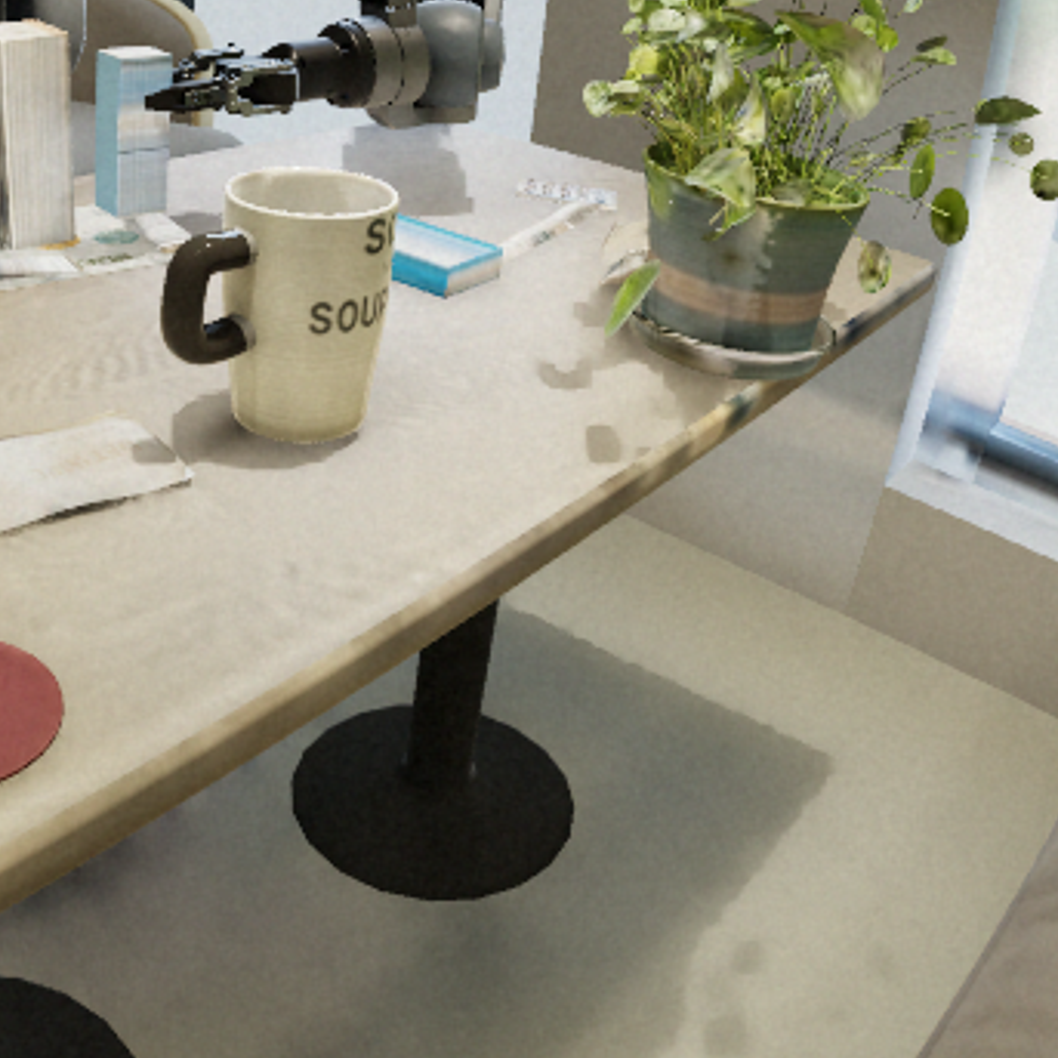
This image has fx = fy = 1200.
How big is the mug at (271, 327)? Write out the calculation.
Physical size ≈ 14.7 cm
Endpoints: (258, 434), (291, 167)
Apparent size = √((291 - 258)² + (434 - 167)²) = 269 px
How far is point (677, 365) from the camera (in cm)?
78.3
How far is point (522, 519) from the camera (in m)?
0.589
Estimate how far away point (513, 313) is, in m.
0.840
